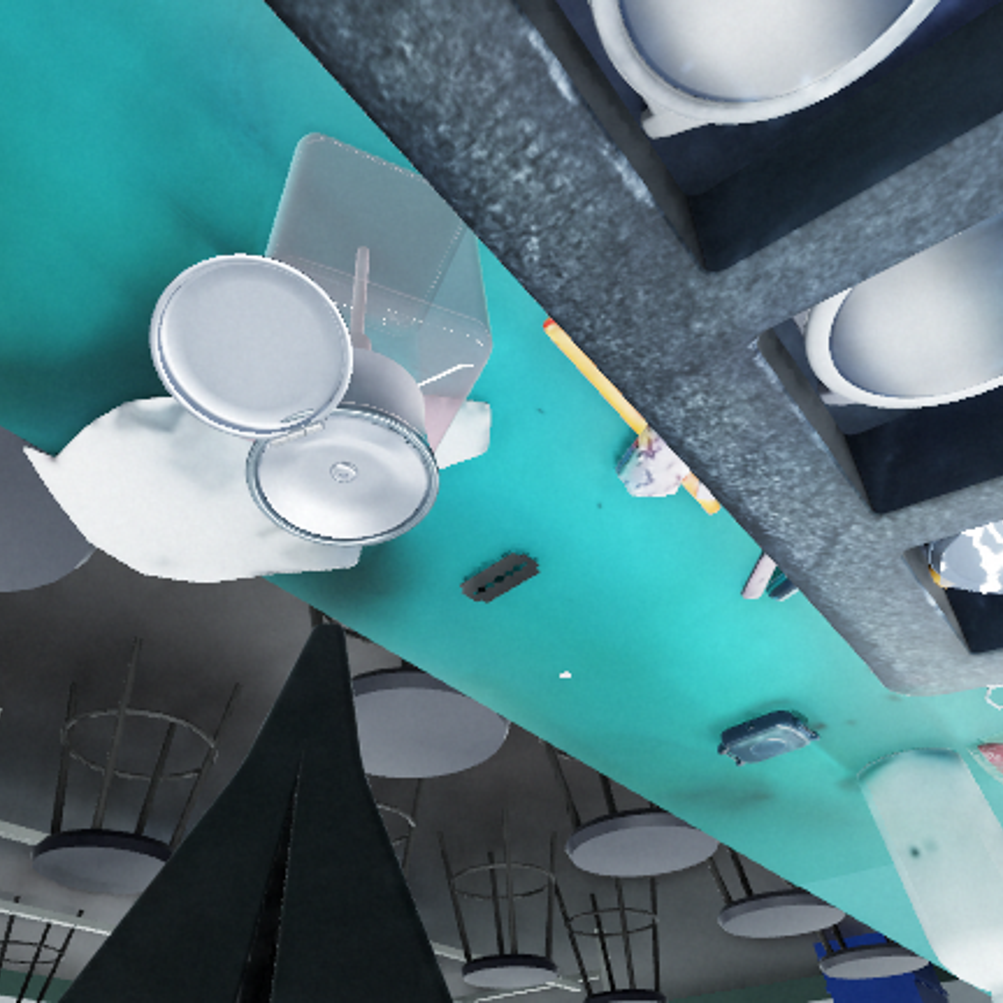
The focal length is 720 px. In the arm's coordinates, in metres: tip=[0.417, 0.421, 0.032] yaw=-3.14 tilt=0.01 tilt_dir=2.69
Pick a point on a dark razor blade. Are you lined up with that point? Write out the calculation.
Dark razor blade: pixel (504, 565)
Going straight down, the gripper lands at: (347, 457)
Offset right in the image ≈ 0.062 m
Offset up in the image ≈ -0.172 m
Image right, in the arm's axes = (cos(yaw), sin(yaw)) = (cos(-3.14), sin(-3.14)) = (-1.000, -0.002)
Image up, in the arm's axes = (-sin(yaw), cos(yaw)) = (0.002, -1.000)
Move = offset right · image right + offset up · image up = 0.062 · (-1.000, -0.002) + (-0.172) · (0.002, -1.000) = (-0.062, 0.172) m
Goal = tip + move = (0.417, 0.421) + (-0.062, 0.172) = (0.355, 0.593) m
Distance to move = √((-0.062)² + 0.172²) = 0.183 m
Lined up (within 0.02 m)? 0.183 ≥ 0.02, so no
